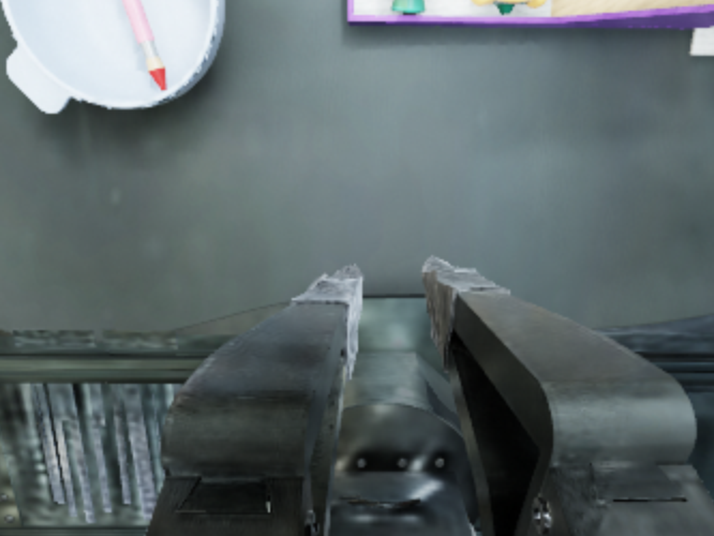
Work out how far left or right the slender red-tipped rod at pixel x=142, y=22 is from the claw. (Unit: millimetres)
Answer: left by 137 mm
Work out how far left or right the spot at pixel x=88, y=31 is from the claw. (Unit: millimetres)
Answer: left by 181 mm
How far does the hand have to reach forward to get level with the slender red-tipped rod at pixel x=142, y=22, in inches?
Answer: 9 in
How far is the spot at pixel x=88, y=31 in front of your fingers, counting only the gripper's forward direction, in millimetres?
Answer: 252 mm
